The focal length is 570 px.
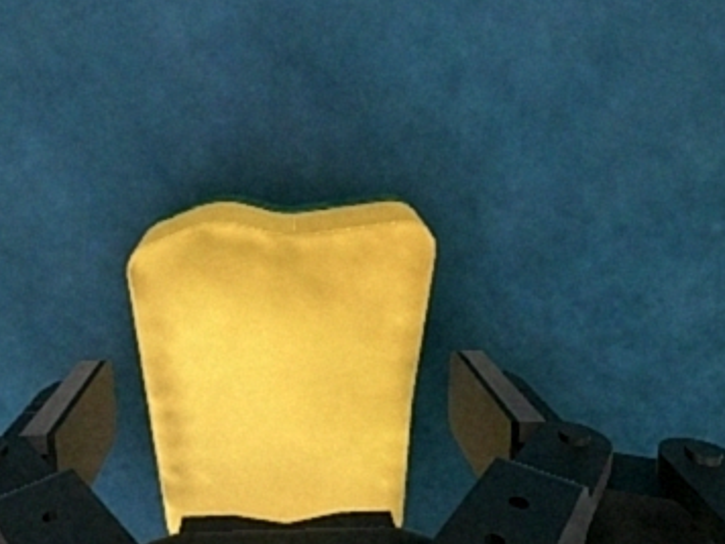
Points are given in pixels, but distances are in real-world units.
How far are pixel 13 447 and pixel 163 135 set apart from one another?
0.275 ft

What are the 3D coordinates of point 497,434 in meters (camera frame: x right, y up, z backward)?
(0.025, -0.032, -0.122)

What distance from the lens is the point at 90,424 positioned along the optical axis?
12.1 cm

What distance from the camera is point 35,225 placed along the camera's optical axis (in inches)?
5.82

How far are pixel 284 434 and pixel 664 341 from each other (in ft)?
0.40

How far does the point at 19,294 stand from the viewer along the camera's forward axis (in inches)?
6.12

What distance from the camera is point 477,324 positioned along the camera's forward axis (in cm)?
18.1

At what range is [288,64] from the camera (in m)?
0.14

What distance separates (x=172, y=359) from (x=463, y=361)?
7.2 cm

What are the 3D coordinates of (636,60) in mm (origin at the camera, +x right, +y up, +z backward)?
(69, 56, -156)

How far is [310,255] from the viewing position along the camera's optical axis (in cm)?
13.6

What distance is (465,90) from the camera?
0.15m

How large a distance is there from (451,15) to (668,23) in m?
0.06

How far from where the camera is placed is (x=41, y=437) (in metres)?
0.10

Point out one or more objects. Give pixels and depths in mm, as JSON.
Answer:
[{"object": "yellow sponge", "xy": [296, 318], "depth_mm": 142}]
